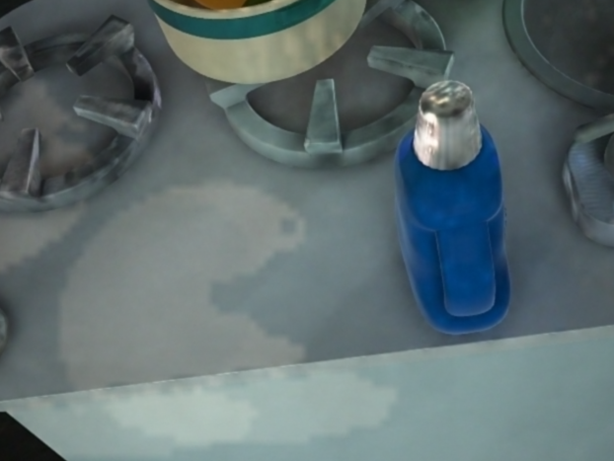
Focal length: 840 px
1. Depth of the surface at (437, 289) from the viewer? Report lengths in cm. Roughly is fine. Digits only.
36
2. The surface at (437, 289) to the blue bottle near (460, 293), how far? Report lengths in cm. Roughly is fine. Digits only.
3
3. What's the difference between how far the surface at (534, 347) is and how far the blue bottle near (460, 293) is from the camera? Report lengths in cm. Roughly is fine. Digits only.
6
